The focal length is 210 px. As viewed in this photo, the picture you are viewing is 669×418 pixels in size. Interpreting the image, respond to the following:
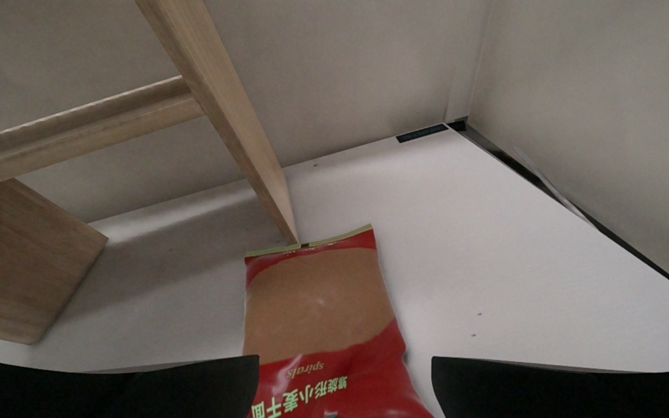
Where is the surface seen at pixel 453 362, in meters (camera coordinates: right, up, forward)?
(0.038, -0.049, 0.067)

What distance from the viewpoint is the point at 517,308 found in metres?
0.208

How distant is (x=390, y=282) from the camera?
0.253 meters

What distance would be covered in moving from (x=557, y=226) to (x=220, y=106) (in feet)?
1.285

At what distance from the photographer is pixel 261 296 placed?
0.211m

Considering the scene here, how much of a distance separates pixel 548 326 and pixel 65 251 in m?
0.681

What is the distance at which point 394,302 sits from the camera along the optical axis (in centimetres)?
23.6

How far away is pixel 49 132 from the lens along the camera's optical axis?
7.89 inches

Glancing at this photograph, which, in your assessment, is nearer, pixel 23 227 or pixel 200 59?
pixel 200 59

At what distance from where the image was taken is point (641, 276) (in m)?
0.205

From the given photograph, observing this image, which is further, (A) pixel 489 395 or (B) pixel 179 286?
(B) pixel 179 286

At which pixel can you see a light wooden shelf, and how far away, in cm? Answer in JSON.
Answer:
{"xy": [43, 270], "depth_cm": 32.9}

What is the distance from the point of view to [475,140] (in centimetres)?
85.7

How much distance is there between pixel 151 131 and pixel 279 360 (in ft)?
0.689

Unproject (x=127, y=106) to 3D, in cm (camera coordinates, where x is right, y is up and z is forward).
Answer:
(-20.3, 10.1, 20.8)

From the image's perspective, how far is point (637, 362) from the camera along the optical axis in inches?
6.57

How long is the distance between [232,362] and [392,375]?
156 mm

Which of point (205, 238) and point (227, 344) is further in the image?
point (205, 238)
